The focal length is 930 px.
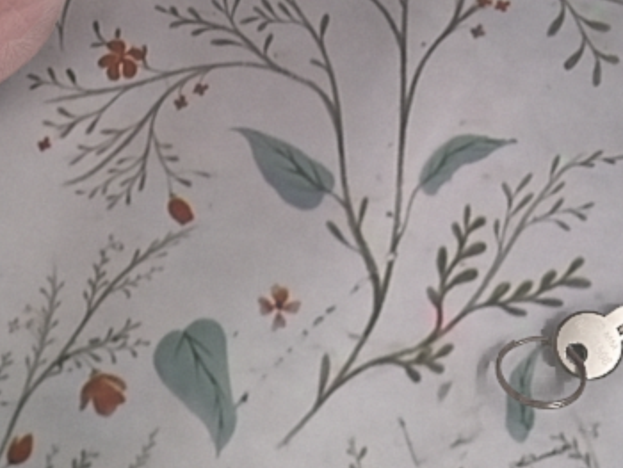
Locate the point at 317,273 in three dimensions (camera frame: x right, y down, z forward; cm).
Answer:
(0.1, 1.0, 24.0)

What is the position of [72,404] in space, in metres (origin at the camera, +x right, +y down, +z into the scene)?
(-0.060, 0.043, 0.231)

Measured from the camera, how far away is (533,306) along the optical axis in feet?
0.767

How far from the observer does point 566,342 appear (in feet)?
0.738

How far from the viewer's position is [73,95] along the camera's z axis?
0.264 m

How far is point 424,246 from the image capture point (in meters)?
0.241

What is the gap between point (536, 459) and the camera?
22.0cm

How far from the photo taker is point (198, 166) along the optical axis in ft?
0.832

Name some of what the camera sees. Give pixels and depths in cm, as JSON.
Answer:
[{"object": "silver key", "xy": [607, 337], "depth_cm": 22.6}]

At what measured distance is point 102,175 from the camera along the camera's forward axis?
0.254 meters

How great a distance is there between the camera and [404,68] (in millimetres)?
261
